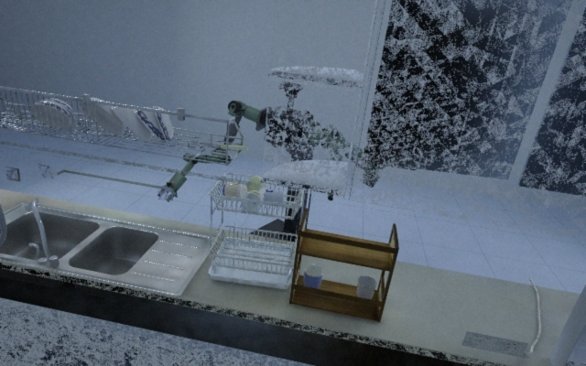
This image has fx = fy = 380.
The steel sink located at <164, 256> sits 1.91 metres from the camera.
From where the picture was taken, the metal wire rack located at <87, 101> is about 1.36 metres away.
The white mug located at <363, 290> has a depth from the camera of 1.69 metres.
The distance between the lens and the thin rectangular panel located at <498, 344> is 1.46 metres.
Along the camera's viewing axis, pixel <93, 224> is 2.14 metres out.
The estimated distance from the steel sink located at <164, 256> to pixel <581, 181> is 1.84 metres.
